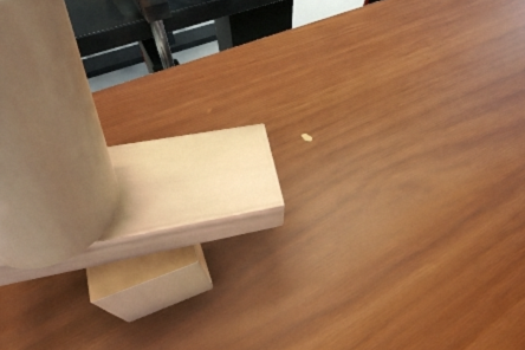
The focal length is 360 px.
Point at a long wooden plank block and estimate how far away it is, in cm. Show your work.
Pixel: (234, 170)
Endpoints: (121, 145), (144, 255)
Apparent span = √((144 − 121)² + (255 − 145)²) = 112 px
Physical span ≈ 3.1 cm
Distance = focal length × physical span ÷ apparent span = 360 × 3.1 ÷ 112 = 10.0 cm
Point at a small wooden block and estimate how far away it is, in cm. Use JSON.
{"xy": [180, 282], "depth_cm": 10.7}
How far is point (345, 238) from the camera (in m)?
0.139
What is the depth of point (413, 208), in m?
0.148
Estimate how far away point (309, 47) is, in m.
0.200
